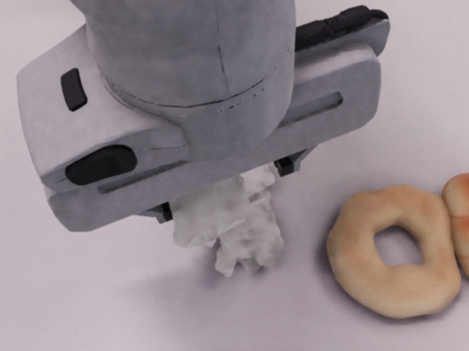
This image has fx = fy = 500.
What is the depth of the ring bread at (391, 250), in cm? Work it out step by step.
Physical size ≈ 10.0 cm
Endpoints: (380, 189), (403, 317)
Size in the image = √((403 - 380)² + (317 - 189)²) = 130 px
Distance from the camera = focal length × physical size / size in the image = 500 × 10.0 / 130 = 38.5 cm
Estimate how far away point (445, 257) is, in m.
0.376
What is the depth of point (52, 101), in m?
0.224
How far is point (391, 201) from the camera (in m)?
0.399
